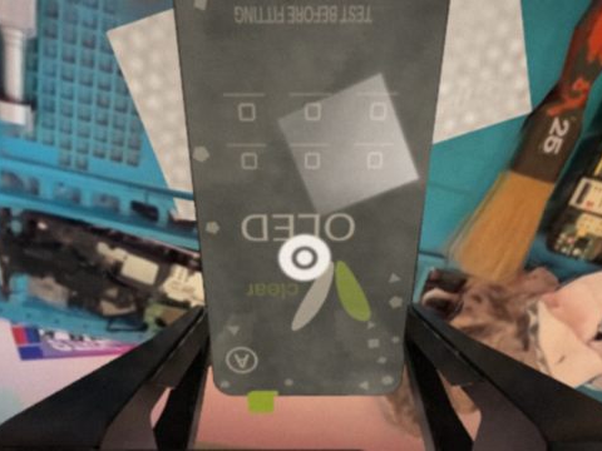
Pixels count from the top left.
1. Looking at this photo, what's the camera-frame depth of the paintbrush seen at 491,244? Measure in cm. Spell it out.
Twenty-two centimetres.
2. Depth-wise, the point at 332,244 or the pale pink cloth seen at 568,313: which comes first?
The point at 332,244.
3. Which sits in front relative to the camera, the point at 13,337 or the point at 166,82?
The point at 166,82.
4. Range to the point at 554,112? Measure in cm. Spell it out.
Nineteen centimetres.
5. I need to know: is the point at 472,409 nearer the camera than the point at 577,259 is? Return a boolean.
False
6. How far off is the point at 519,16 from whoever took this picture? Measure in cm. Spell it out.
Eighteen centimetres.
